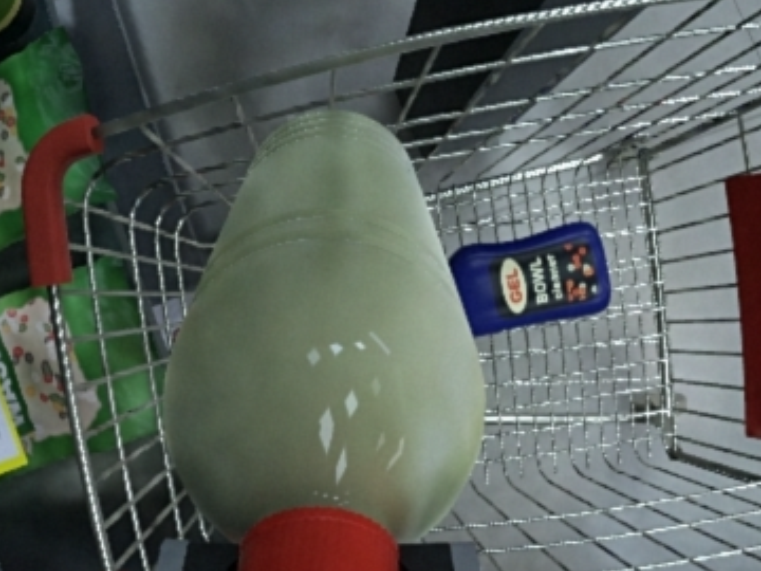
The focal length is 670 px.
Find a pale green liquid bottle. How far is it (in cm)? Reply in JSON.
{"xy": [345, 375], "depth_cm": 12.7}
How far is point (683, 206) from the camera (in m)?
1.073
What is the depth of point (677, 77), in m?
0.409
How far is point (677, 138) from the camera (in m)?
0.594
